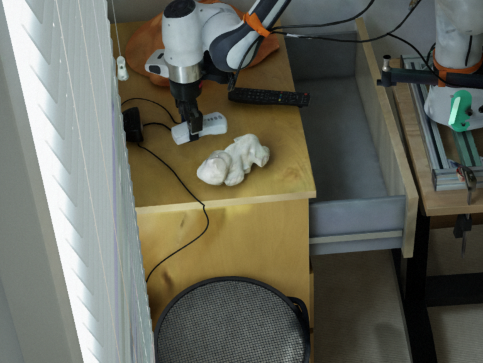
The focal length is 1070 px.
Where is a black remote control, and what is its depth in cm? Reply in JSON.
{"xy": [277, 96], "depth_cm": 273.1}
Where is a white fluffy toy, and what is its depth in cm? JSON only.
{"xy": [231, 164], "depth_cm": 249.2}
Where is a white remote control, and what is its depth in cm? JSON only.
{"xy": [213, 120], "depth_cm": 252.7}
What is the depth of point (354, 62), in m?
3.183
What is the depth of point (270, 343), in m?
2.615
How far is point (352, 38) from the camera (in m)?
3.126
